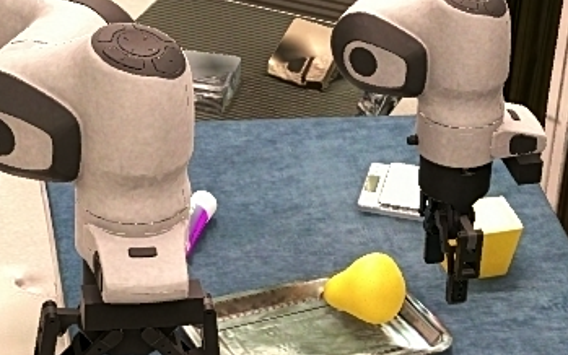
<question>Which is nearest the camera out of the yellow pear at (363,293) and point (565,225)? Return JSON.</question>
<answer>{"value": "yellow pear at (363,293)"}</answer>
<question>In terms of depth, which comes first from the camera: point (96,261) or point (353,354)? Return JSON.</question>
<answer>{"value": "point (96,261)"}</answer>
<question>Point (565,225) is how far from the yellow pear at (363,293) (meters)? Return JSON.</question>
<answer>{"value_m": 0.71}</answer>
<question>What's the distance between point (25,114) and point (550,12) (meters)? Return JSON.</question>
<answer>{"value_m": 1.47}</answer>
